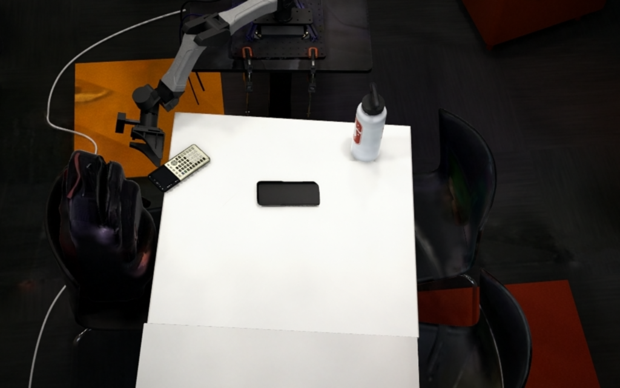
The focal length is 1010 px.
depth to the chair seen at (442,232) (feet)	11.1
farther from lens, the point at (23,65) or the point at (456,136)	point at (23,65)
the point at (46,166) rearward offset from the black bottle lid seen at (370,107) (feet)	3.2
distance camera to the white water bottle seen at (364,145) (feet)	10.2
